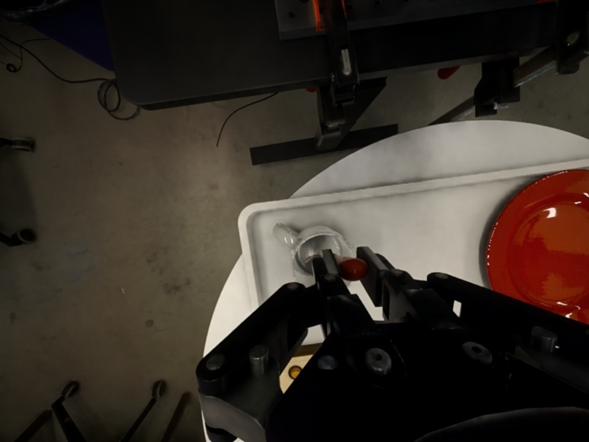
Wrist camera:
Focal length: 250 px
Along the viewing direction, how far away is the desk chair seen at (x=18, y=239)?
108.4 centimeters
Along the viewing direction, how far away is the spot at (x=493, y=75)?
29.0 centimeters
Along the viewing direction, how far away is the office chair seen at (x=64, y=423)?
109.0 centimeters
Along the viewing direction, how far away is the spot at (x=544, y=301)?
40.6 centimeters
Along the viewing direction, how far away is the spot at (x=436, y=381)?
6.8 centimeters
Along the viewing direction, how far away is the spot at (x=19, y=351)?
118.1 centimeters
